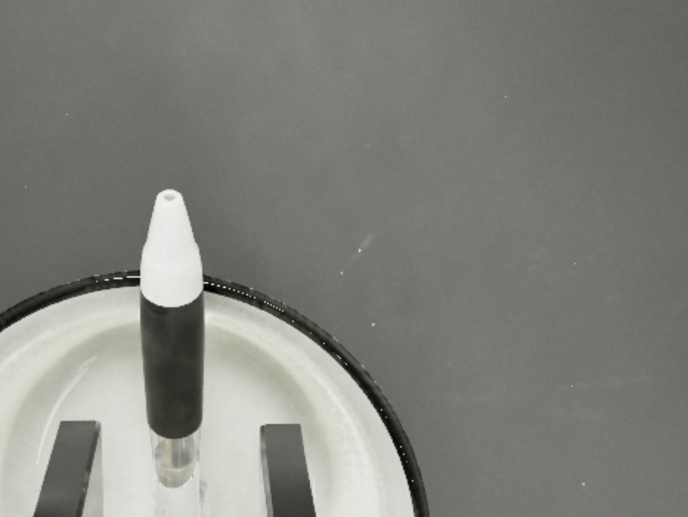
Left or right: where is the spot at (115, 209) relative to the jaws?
Left.

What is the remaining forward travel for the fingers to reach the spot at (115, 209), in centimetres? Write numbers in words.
Ten centimetres.

